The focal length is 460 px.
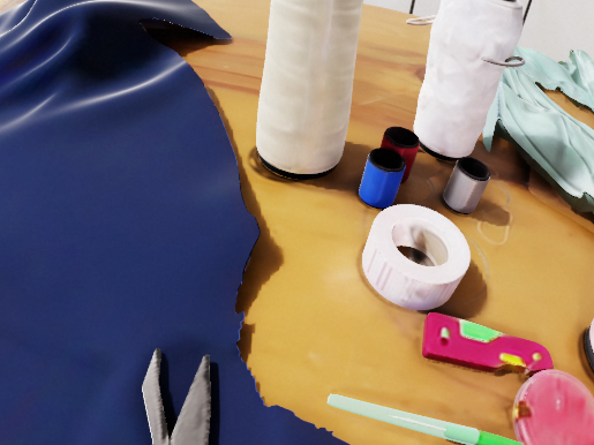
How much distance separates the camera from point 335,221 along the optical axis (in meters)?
0.26

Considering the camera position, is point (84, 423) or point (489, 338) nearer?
point (84, 423)

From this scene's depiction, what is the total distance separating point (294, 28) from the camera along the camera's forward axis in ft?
0.72

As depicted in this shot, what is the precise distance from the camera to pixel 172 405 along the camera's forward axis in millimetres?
170

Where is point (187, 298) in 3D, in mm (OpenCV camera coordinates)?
(-50, 34, 202)

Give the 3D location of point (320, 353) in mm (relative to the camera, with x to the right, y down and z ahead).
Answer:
(11, 58, 201)

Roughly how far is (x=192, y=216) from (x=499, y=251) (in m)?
0.18

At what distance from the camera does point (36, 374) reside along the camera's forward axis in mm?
170

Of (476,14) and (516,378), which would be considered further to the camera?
(476,14)

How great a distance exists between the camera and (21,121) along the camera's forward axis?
0.960 feet

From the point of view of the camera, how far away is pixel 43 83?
321 millimetres

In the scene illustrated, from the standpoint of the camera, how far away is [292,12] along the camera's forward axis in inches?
8.43

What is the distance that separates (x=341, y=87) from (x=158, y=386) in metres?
0.18

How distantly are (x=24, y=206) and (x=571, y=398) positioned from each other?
31.3 centimetres

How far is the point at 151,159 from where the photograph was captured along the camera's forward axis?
0.27m

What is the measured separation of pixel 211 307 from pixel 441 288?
0.358 ft

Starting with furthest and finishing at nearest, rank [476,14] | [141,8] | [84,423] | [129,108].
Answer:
[141,8] → [129,108] → [476,14] → [84,423]
